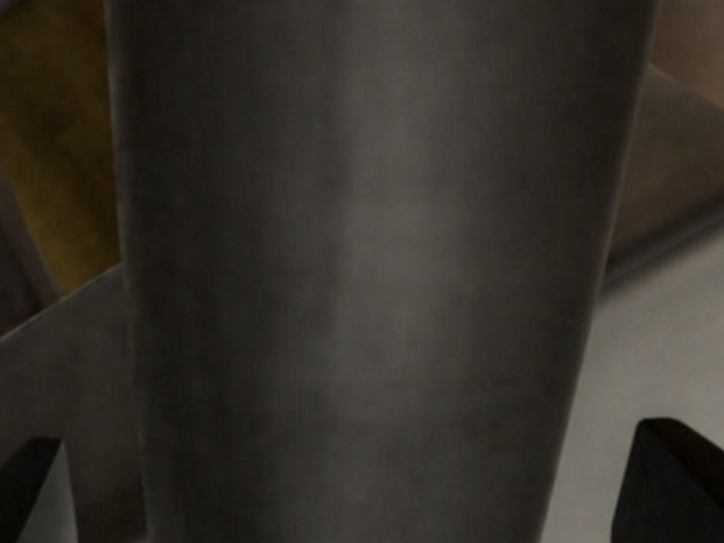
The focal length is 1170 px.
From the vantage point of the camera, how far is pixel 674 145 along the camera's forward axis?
0.438 feet

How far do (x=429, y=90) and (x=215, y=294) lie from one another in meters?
0.018

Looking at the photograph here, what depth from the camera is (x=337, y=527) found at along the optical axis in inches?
3.02

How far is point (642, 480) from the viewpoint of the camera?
9.2 centimetres

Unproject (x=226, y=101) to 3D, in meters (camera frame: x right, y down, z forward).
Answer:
(-0.007, -0.009, 0.061)

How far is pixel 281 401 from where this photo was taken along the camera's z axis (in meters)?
0.071

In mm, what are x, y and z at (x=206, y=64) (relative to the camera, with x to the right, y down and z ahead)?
(-8, -11, 60)

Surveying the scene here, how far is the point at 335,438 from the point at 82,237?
0.372m

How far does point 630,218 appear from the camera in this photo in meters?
0.126

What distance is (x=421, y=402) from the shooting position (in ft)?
0.234

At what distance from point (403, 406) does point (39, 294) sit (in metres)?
0.090

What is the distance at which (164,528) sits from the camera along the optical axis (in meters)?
0.085

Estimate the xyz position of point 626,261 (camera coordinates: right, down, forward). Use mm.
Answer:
(27, -1, 123)

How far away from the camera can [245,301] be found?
68mm

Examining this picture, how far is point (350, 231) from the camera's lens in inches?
2.52
